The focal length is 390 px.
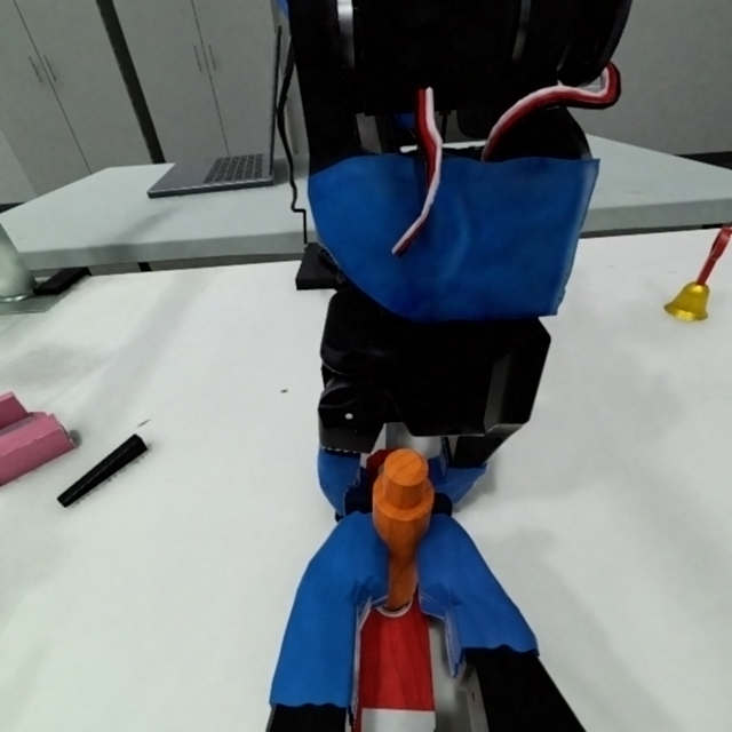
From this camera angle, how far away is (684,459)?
0.192 metres

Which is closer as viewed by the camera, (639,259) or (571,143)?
(571,143)

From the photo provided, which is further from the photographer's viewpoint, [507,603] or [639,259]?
[639,259]

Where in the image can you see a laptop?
[224,168]

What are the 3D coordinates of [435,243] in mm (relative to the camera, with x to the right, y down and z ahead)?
(16, -29, 90)

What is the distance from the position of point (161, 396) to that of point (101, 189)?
75.5cm

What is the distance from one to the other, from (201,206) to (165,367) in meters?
0.453

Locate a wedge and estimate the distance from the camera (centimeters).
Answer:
(95,478), 19.5 centimeters

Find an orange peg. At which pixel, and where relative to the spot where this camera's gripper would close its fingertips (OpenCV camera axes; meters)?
(408, 493), offset (0.007, -0.014, -0.026)

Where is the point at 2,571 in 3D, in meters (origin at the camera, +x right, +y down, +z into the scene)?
(-0.156, 0.088, 0.166)

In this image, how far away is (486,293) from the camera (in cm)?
9.8

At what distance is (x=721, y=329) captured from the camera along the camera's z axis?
278 millimetres

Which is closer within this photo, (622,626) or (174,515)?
(622,626)

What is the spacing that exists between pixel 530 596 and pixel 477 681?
8.7 centimetres

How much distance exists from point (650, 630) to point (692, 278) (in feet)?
1.075

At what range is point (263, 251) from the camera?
52.3 centimetres

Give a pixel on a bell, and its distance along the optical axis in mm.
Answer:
(692,305), 287 mm

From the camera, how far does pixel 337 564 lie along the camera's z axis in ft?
0.303

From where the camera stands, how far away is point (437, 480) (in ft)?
0.518

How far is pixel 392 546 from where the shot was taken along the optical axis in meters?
0.099

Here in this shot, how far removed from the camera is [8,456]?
0.647ft
